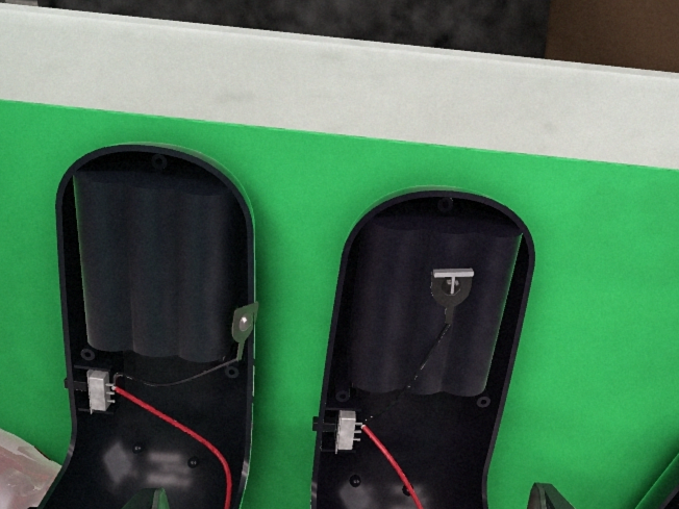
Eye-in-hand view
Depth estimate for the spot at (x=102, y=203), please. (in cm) 16 cm
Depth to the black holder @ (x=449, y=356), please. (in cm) 17 cm
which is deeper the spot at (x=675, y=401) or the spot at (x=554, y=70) the spot at (x=675, y=401)
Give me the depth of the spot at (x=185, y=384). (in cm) 21 cm
